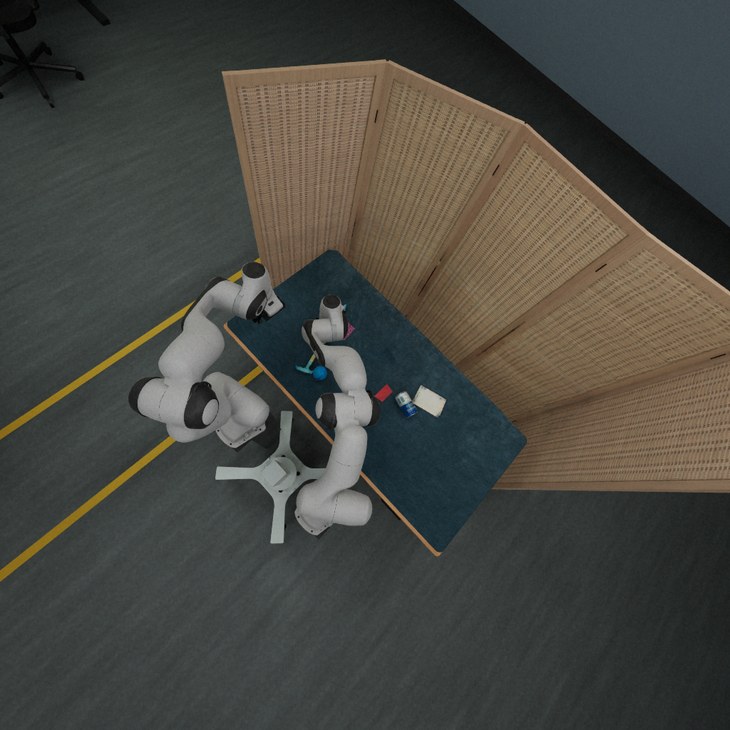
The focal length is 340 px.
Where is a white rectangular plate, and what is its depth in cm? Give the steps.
Pixel: (435, 402)
Opposite edges: (415, 393), (442, 409)
Size in pixels = sqrt((442 - 415)^2 + (409 - 393)^2) = 31 px
True size: about 15.2 cm
Depth = focal length * true size / size in pixels = 340 * 15.2 / 31 = 166.7 cm
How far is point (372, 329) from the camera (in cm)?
174.4
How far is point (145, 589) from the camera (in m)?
1.869
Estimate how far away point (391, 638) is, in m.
1.985
